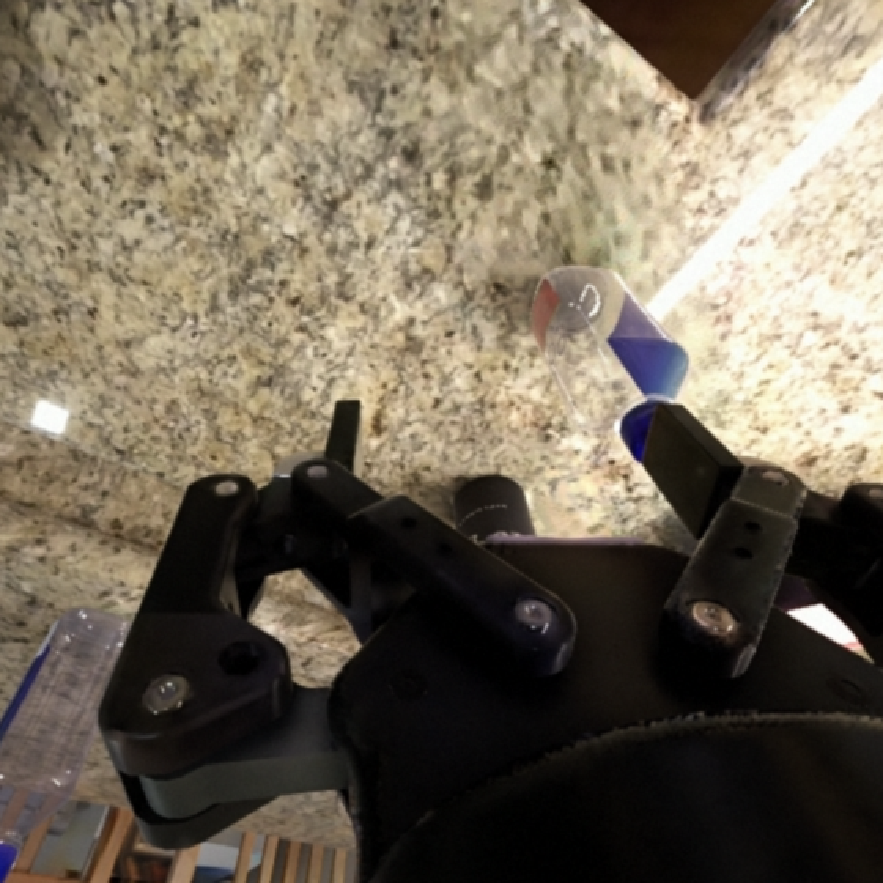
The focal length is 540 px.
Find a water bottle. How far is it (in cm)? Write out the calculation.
Pixel: (22, 786)
Edge pixels: (6, 707), (87, 752)
Size in pixels = sqrt((87 - 6)**2 + (752 - 707)**2) = 93 px
True size ~ 6.6 cm
Depth = focal length * true size / size in pixels = 540 * 6.6 / 93 = 38.3 cm
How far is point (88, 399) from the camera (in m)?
0.47
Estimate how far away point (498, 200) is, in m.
0.37
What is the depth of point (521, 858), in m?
0.04
